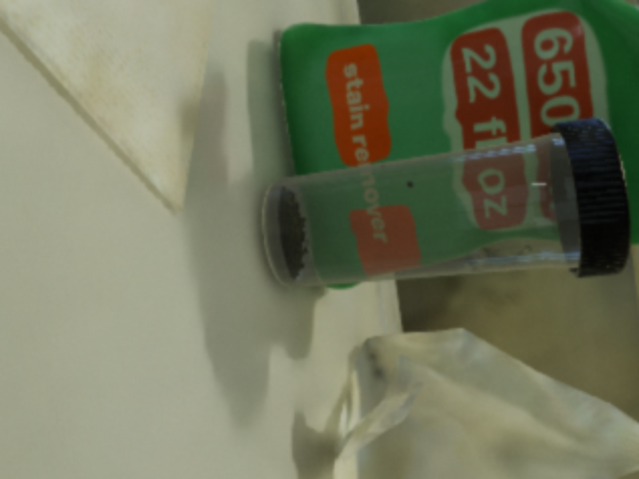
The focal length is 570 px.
Q1. Find the distance between the clear jar at (486, 194) and the spot at (549, 373). (in meters) Number only.
A1. 0.666

Q2. does the clear jar at (486, 194) sit closer to the lens than the spot at (549, 373) does
(yes/no)
A2. yes

Q3. Compare the spot at (35, 113) with the spot at (162, 39): which one is closer to the camera?
A3. spot at (35, 113)

Q4. Compute the depth of the spot at (301, 9) in camera coordinates. (in meters) Number only.
A4. 0.300

Q5. Can you tell if the spot at (21, 186) is closer to the camera than the spot at (619, 375)? (yes/no)
A5. yes

Q6. Check whether the distance from the camera to the spot at (394, 415) is below 0.5 meters. (yes/no)
A6. yes

Q7. The spot at (35, 113) from the spot at (619, 375), distance, in meters? Number only.
A7. 0.801

